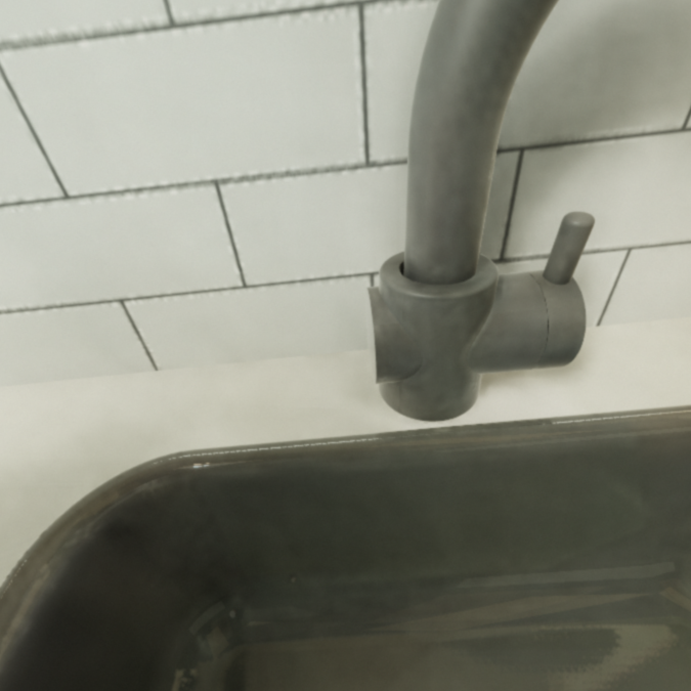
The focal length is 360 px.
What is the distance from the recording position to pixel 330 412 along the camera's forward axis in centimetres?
13.2

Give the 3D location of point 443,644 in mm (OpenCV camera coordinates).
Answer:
(33, 103, 120)

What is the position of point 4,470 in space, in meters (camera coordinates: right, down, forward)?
(-0.118, 0.044, 0.122)

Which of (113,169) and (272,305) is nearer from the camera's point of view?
(113,169)

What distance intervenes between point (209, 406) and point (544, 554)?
134mm

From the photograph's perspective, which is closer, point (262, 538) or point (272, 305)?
point (262, 538)

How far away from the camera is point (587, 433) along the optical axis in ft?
0.358

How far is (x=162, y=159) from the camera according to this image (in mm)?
115

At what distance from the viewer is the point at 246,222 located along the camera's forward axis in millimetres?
127

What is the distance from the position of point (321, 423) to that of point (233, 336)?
56mm

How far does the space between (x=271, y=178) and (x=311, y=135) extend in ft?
0.059

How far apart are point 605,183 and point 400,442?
0.363 ft

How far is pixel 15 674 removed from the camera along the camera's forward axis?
7.6 centimetres

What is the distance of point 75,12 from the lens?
0.314 feet

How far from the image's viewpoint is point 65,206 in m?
0.121

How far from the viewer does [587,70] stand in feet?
0.356
